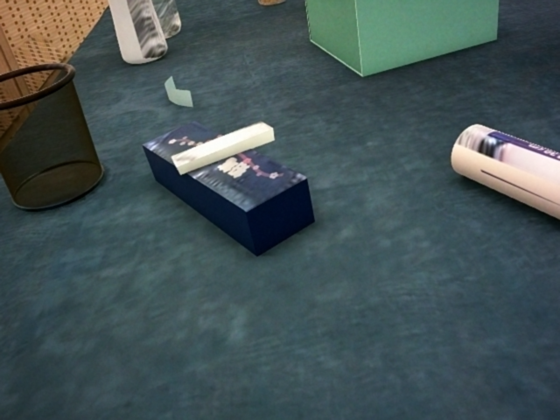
### Where along the depth axis is the paper strip @ (183, 97), counting from the camera?
603 mm

### Estimate how far from the lens the white bottle @ (135, 42) is.
747 mm

### I'd like the distance from the camera to the dark blue box @ (231, 192).
365 mm

